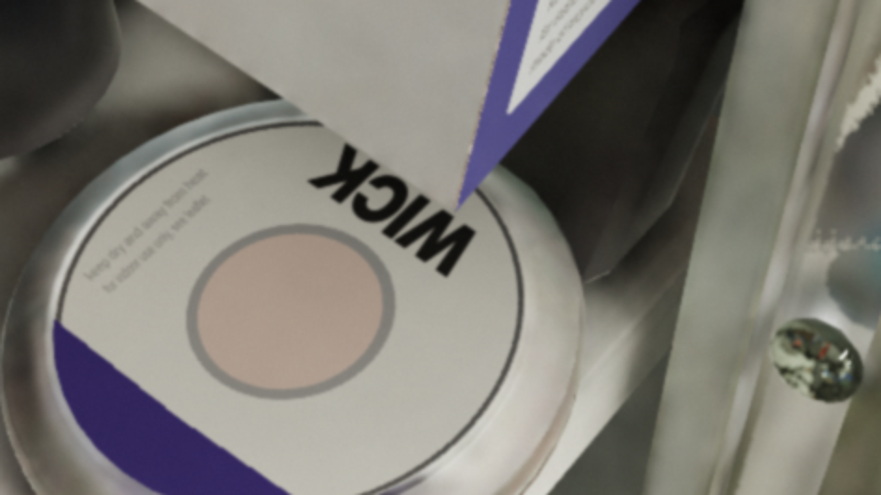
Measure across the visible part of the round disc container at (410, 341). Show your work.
True size ≈ 4.4 cm
Opposite edges: (18, 283), (556, 445)
Size in the image = √((556 − 18)² + (445 − 283)²) = 562 px
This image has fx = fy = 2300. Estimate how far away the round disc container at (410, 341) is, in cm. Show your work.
Depth = focal length × true size / size in the image = 2300 × 4.4 / 562 = 18.0 cm
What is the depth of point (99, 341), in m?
0.18
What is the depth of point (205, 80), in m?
0.21
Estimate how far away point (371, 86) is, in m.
0.14
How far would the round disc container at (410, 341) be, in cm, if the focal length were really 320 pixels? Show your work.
Depth = focal length × true size / size in the image = 320 × 4.4 / 562 = 2.5 cm
